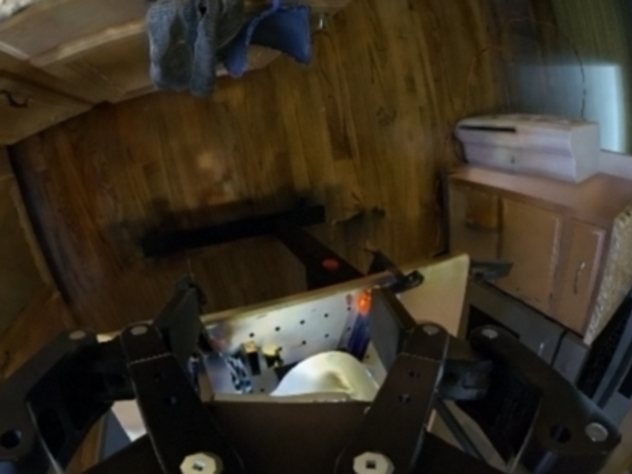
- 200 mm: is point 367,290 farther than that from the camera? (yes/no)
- Yes
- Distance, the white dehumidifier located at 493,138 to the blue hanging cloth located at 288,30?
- About 1141 mm
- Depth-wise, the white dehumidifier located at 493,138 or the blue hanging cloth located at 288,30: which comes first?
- The blue hanging cloth
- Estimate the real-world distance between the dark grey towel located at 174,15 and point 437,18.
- About 1456 mm
